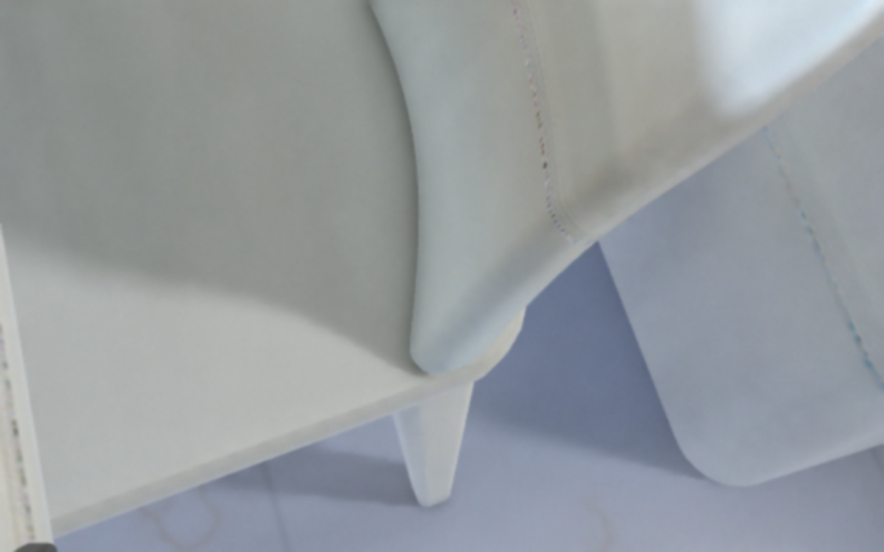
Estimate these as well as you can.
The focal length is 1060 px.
Question: For the next grasp on pixel x=409, y=334, shift left or shift right? Reply in plain English.
Answer: Left!

Question: I need to center on pixel x=167, y=436. Shift left or right? Reply in plain English.
Answer: Pretty sure it's left.

Question: Along the gripper frame's vertical axis, how far is pixel x=775, y=60 from where the gripper points? Reply in plain English.
Answer: Pixel x=775, y=60 is 0.9 centimeters up.

Question: Suppose you drive the end effector forward by 27 centimeters. Would you still come up short of pixel x=775, y=60? Reply YES or NO.
Answer: NO.

